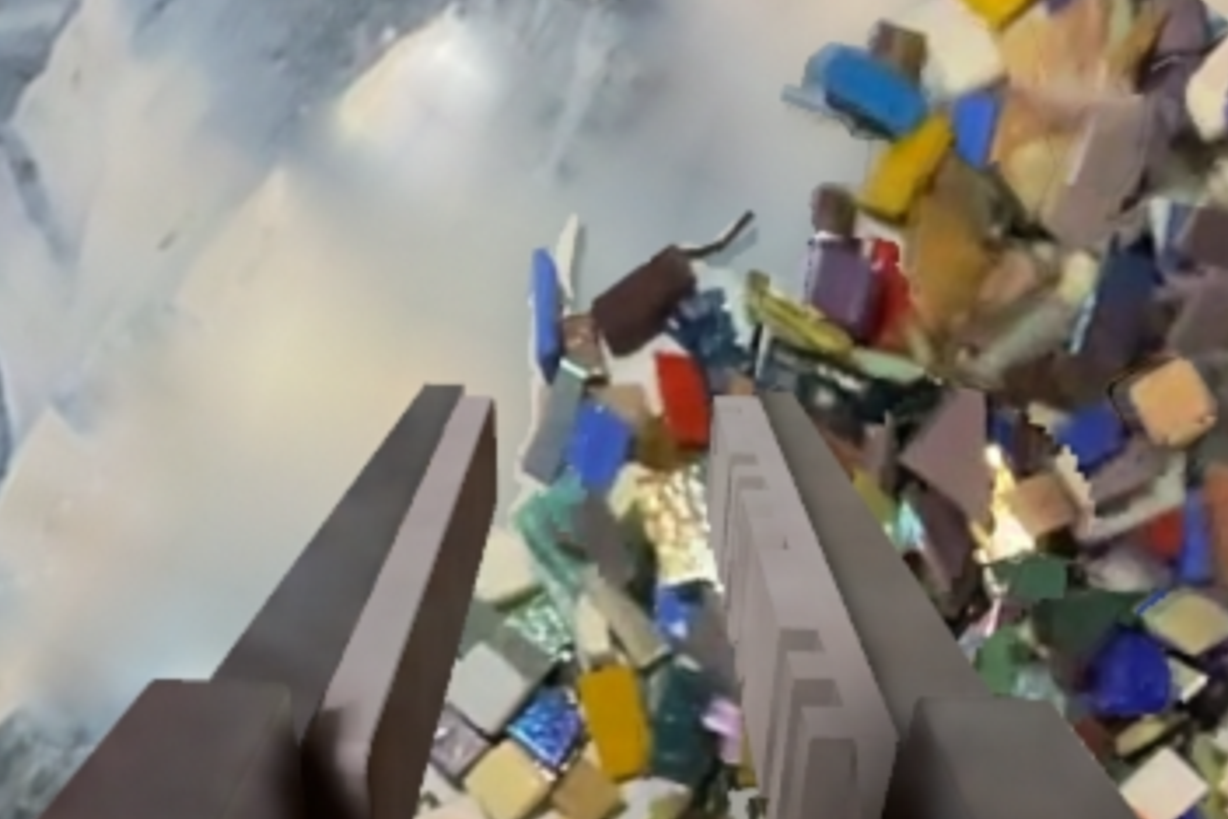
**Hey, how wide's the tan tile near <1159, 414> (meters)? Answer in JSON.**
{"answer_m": 0.014}

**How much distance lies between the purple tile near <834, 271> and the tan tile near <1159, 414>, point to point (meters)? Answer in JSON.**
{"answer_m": 0.058}

